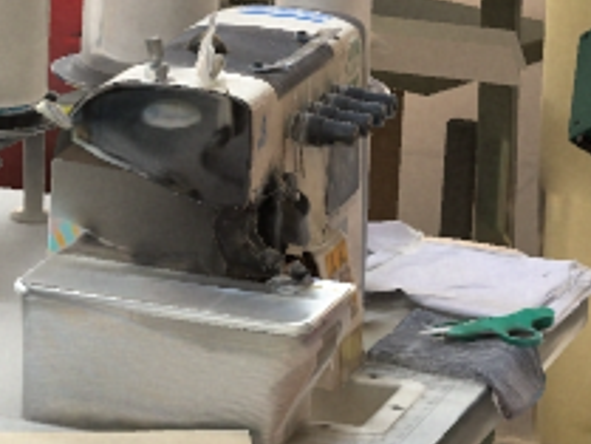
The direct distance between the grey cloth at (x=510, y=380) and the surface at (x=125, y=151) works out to 0.35 metres.
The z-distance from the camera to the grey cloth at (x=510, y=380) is 3.26 metres.
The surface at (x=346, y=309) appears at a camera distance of 3.13 metres.
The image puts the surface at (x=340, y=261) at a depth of 3.23 metres.
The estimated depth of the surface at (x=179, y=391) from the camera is 3.08 metres.
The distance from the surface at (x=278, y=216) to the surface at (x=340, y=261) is 0.09 metres.
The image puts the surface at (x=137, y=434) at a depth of 3.03 metres.
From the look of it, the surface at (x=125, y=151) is 3.12 metres from the camera.
